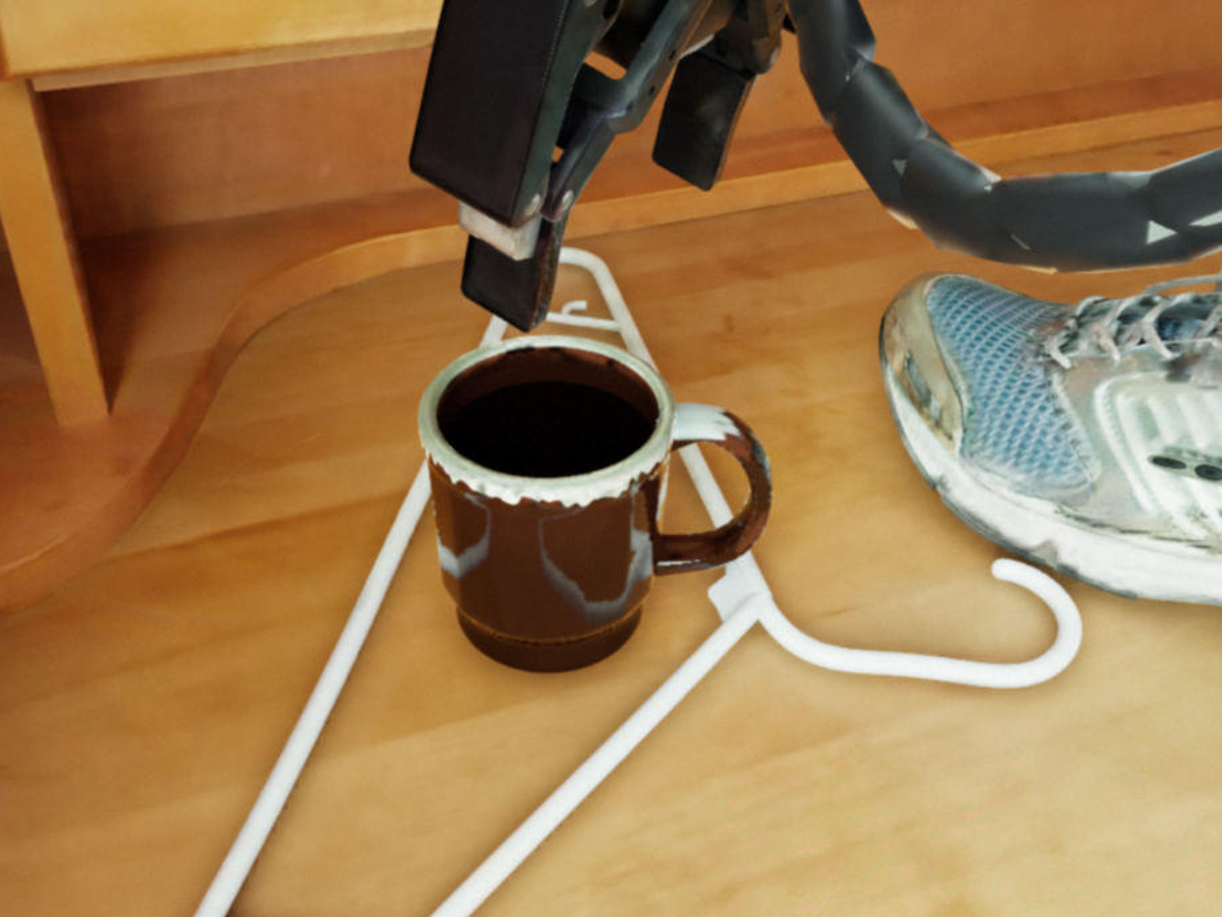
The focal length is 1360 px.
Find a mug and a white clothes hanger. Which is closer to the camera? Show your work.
Mug: pixel (555, 540), depth ≈ 38.6 cm
White clothes hanger: pixel (735, 606), depth ≈ 45.1 cm
Comparison: 38.6 < 45.1
Answer: mug
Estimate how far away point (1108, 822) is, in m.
0.396
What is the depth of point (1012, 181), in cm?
15.3
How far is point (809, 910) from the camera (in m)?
0.368
